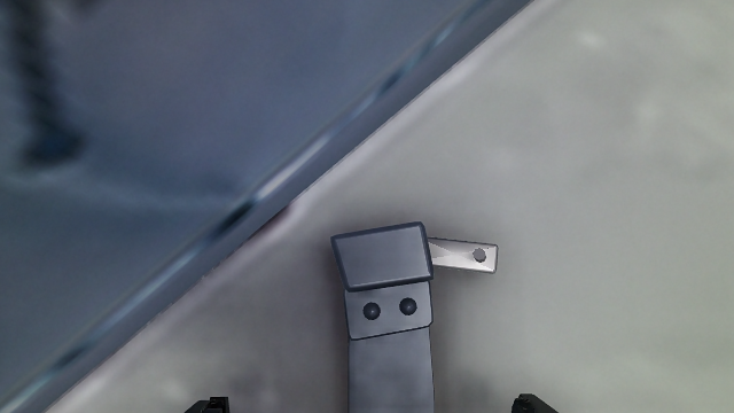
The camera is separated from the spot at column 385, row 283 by 12.2 centimetres.
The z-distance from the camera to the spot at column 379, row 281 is 12.2 centimetres.
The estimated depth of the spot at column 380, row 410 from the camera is 11.8 centimetres.
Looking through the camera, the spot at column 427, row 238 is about 12.4 centimetres away.
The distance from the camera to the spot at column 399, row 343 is 12.1 centimetres.
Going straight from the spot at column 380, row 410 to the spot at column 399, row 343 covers 1.5 centimetres.
